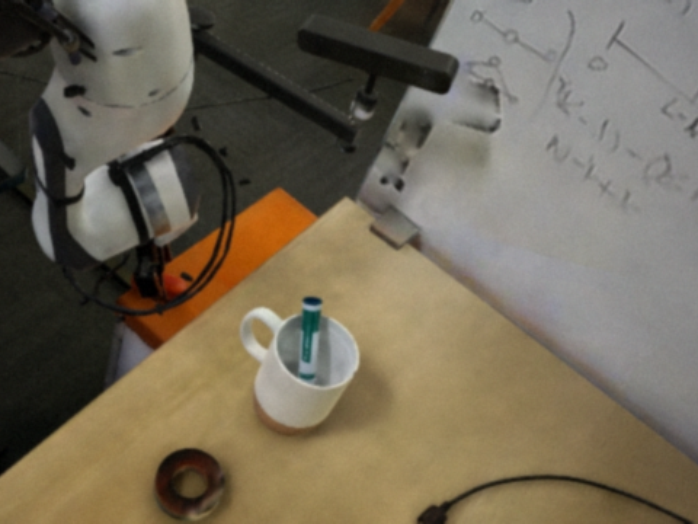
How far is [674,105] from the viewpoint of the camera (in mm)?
794

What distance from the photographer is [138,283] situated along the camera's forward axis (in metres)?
0.984

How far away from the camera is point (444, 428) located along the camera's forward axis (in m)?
0.867

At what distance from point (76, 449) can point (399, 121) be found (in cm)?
56.6

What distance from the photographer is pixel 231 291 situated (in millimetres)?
888

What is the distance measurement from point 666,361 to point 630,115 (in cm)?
32.5

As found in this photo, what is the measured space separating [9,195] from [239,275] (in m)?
0.938

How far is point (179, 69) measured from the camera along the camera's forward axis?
1.903 feet

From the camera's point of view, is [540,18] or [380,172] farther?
[380,172]

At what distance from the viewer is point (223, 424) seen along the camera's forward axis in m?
0.777

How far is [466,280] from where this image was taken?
1068 millimetres

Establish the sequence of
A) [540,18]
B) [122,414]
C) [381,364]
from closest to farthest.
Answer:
[122,414] < [540,18] < [381,364]

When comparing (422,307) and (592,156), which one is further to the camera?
(422,307)

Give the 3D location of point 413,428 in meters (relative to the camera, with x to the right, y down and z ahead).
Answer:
(0.073, 0.188, 0.853)

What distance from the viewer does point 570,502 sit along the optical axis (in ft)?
2.828

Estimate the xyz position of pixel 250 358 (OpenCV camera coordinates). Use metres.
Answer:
(-0.110, 0.109, 0.838)

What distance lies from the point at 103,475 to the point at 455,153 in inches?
22.42
